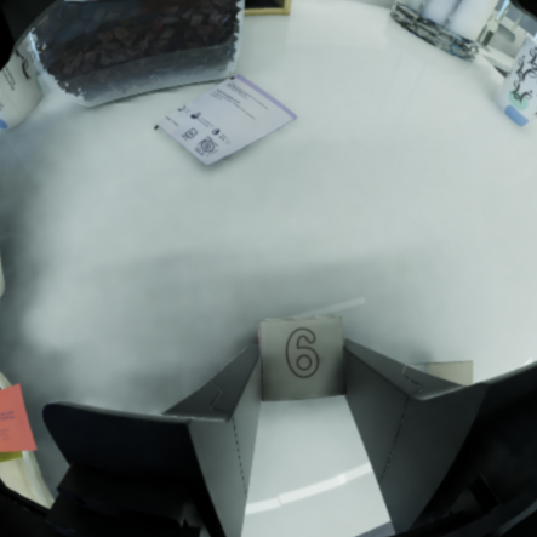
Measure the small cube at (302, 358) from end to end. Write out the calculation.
Physical span: about 3.0 cm
Edge pixels: (260, 361), (344, 356)
Span in pixels = sqrt((344 - 260)^2 + (361 - 356)^2) = 84 px
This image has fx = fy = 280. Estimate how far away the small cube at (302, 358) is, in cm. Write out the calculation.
Distance from the camera = focal length * physical span / span in pixels = 280 * 3.0 / 84 = 10.0 cm
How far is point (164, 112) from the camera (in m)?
0.170
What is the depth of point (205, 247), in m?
0.137
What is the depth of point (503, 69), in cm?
34.8
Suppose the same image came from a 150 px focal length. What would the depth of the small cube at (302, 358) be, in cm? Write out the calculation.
Distance from the camera = focal length * physical span / span in pixels = 150 * 3.0 / 84 = 5.4 cm
